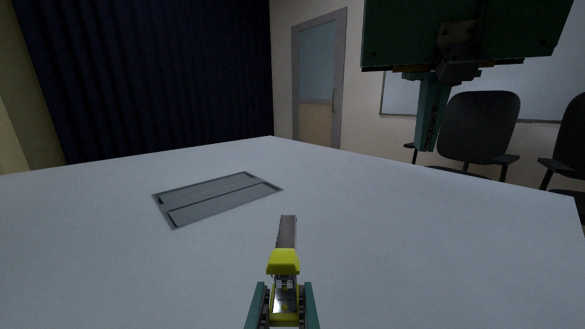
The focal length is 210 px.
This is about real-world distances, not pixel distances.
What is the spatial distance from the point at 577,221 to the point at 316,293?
789 millimetres

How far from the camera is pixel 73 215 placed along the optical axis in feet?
2.203

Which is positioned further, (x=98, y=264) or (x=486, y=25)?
(x=98, y=264)

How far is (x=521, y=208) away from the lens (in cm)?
67.5

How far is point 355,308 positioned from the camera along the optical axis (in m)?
0.362

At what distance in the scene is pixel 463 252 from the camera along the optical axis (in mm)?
489

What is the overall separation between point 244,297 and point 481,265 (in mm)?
488

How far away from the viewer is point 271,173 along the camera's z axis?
1020mm

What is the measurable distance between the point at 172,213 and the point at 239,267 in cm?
35.1

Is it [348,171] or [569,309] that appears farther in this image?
[348,171]

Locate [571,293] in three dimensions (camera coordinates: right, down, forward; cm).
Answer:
(50.1, 23.1, 38.4)

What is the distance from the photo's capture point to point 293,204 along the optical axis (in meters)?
0.721

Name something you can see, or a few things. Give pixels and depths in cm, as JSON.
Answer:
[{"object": "grey cable tray cover", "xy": [164, 206], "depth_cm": 71.3}]

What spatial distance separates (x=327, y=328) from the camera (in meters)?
0.331

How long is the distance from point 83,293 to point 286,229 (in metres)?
0.486

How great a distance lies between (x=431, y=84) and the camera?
0.692 ft

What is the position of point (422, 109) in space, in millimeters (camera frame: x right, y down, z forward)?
(138, -58, 227)

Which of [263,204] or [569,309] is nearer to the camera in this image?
[569,309]
